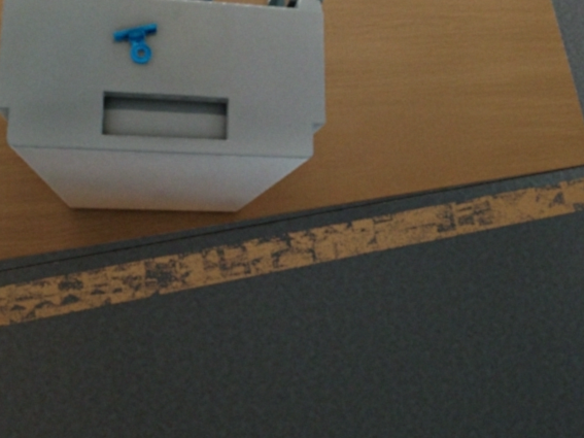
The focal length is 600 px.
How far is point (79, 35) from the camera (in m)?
0.697
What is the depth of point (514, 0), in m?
1.496
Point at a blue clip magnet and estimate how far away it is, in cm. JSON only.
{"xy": [138, 45], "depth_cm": 70.5}
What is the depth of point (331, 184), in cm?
132.7
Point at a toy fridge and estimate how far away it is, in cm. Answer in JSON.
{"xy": [238, 132], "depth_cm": 71.0}
